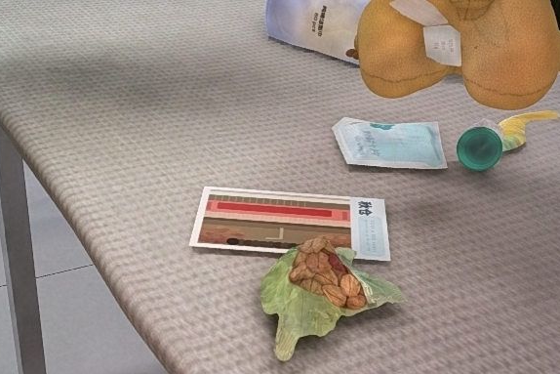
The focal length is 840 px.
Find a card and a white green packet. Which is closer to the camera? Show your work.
Card: at (233, 224), depth ≈ 61.0 cm
White green packet: at (397, 145), depth ≈ 71.3 cm
Compare the depths: 61.0 < 71.3
Closer: card
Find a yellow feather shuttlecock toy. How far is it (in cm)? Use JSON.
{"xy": [483, 155], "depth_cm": 69.2}
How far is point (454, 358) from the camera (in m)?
0.491
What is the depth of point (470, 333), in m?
0.512
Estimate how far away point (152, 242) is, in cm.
59.5
